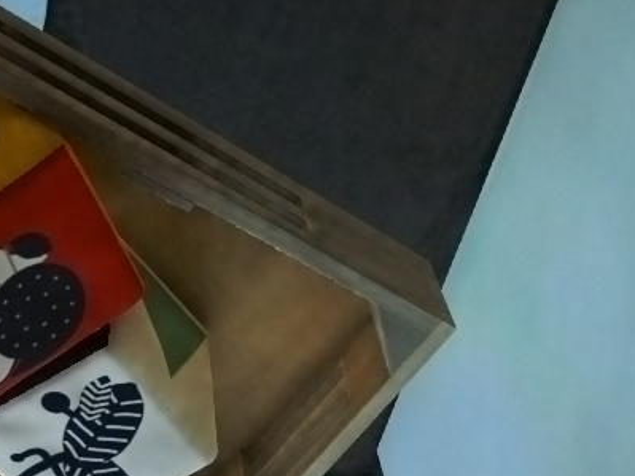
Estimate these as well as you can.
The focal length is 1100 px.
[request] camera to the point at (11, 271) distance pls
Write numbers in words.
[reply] three hundred eighty-one millimetres
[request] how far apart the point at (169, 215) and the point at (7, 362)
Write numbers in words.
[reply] one hundred thirteen millimetres
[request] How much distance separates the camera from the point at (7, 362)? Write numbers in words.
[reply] three hundred ninety-five millimetres
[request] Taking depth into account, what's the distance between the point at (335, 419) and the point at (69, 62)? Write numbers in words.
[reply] two hundred five millimetres
